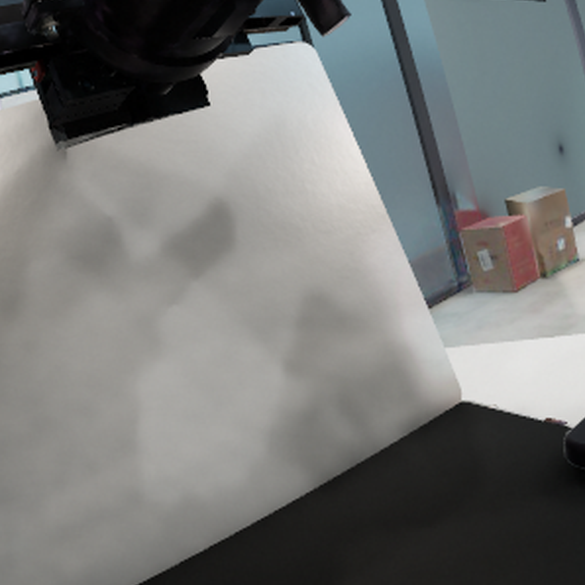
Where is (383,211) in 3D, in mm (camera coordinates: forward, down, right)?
(329, -45, 50)

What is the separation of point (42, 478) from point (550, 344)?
33.7 cm

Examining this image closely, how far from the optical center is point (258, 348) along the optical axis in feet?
0.940

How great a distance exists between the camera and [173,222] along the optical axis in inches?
11.16

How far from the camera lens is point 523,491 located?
22.1 cm

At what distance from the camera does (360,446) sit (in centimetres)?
29.5

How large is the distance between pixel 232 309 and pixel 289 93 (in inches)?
4.94

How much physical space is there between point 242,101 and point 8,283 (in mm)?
151

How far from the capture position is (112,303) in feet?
0.871

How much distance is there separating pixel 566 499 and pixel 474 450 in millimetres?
65

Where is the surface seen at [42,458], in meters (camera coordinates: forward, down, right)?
(0.240, 0.070, -0.110)

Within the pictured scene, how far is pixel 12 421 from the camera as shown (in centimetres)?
23.9

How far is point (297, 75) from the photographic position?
32.6 centimetres

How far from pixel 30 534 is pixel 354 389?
0.563 feet

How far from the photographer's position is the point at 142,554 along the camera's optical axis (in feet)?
0.808

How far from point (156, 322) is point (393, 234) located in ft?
0.455

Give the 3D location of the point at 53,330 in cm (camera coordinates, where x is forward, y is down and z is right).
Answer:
(25.3, 1.6, -10.6)

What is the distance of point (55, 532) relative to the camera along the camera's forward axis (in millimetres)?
235
